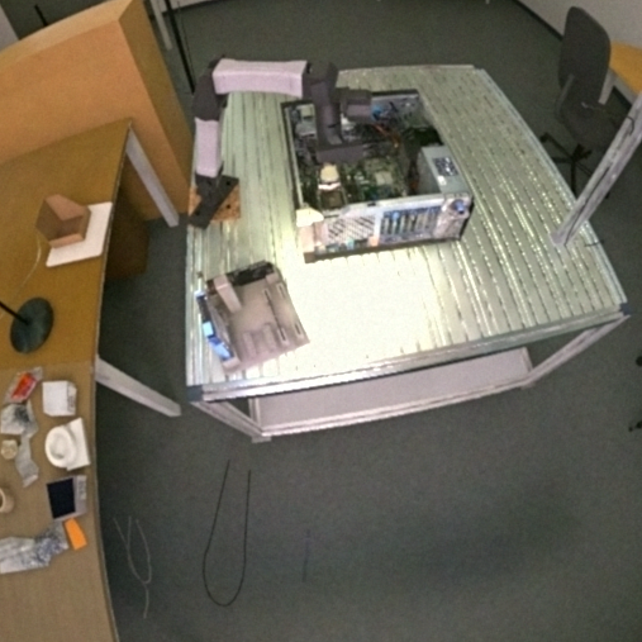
What's the camera depth reading for the flat white rectangle seen at (98, 238)? Round it. Tell me briefly.
1.1 m or so.
Guess how far the hard drive seen at (222, 336) is from the lens. Round it. Tell me briefly.
Somewhere near 0.8 m.
What's the depth to the stand seen at (41, 319)? Round it. Tell me briefly.
Approximately 1.0 m.
The grey parts holder seen at (243, 315) is how far from the camera? Round it. Tell me briefly.
Close to 0.9 m.
What depth does the camera see the point at (542, 600) at? Round it. Tell me briefly.
Approximately 1.2 m.
Which object has the greater depth, the point at (459, 176) or the point at (27, 138)? Tell me briefly.
The point at (27, 138), it's more distant.
Depth reading at the point at (519, 503)? Round it. Tell me briefly.
About 1.4 m from the camera.
From the viewpoint of this shot, is the point at (510, 553) under 2 m away?
yes
